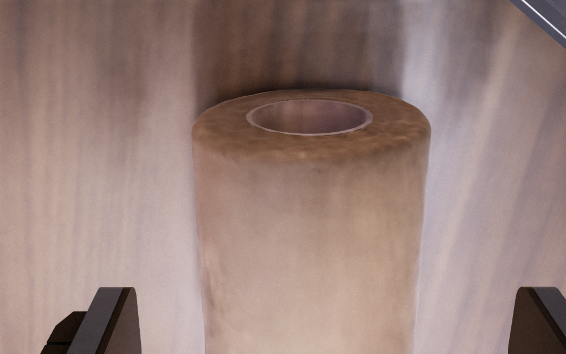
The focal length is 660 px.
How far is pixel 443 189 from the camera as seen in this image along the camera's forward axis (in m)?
0.203

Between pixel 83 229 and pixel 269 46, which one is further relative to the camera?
pixel 83 229

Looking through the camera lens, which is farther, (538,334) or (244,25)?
(244,25)

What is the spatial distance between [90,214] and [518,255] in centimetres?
13.6

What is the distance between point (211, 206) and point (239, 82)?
0.052 meters

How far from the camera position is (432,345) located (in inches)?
8.83

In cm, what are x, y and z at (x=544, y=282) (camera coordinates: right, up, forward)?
(8.5, -3.4, 21.6)

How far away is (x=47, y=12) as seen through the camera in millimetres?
183

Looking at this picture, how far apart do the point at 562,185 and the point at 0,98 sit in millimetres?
170

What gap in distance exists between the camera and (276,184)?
5.47 inches

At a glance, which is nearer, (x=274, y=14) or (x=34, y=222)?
(x=274, y=14)

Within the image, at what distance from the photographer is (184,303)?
8.56 inches

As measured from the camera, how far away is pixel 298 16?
0.184m

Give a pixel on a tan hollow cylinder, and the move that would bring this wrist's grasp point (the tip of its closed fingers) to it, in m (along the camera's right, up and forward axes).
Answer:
(352,188), offset (0.005, 0.028, -0.008)

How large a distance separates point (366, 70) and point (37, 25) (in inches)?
3.67

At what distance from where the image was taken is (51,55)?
18.7 cm

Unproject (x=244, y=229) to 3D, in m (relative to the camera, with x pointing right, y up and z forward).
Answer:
(-0.009, -0.012, 0.146)

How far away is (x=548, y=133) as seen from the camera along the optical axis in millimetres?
197
